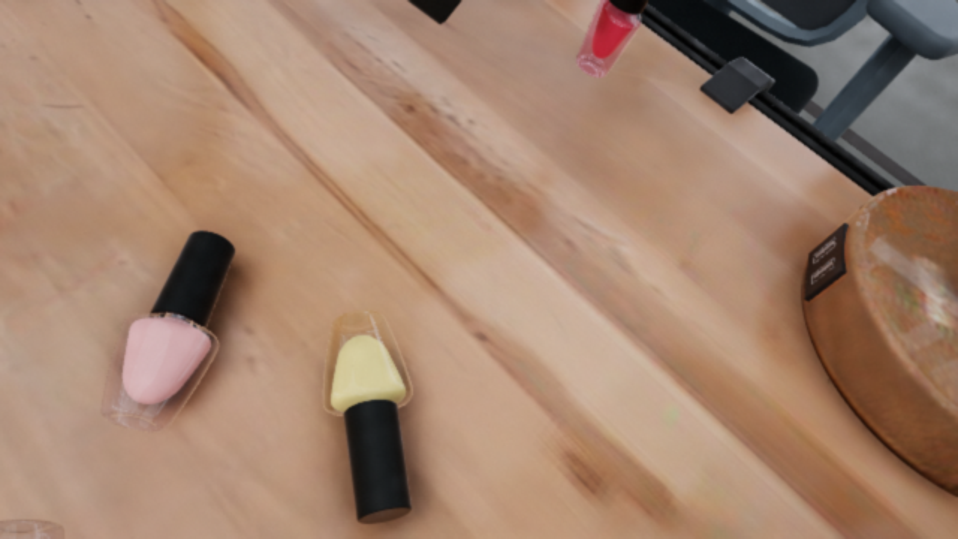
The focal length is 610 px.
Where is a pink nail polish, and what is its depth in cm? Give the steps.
Location: (598, 45)
Opposite edges: (592, 76), (621, 10)
Size in the image = √((621 - 592)² + (76 - 10)²) = 72 px
Real size ≈ 3.0 cm
Depth = focal length × real size / size in the image = 610 × 3.0 / 72 = 25.4 cm
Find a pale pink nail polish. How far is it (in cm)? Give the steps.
Location: (163, 370)
Opposite edges: (138, 430), (177, 314)
Size in the image = √((177 - 138)² + (430 - 314)²) = 122 px
Real size ≈ 3.3 cm
Depth = focal length × real size / size in the image = 610 × 3.3 / 122 = 16.5 cm
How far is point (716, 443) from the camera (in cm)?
21.6
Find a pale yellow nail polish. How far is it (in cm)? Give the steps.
Location: (364, 376)
Opposite edges: (325, 366), (400, 355)
Size in the image = √((400 - 325)² + (366 - 355)²) = 76 px
Real size ≈ 2.3 cm
Depth = focal length × real size / size in the image = 610 × 2.3 / 76 = 18.5 cm
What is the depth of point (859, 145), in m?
1.869
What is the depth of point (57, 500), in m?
0.160
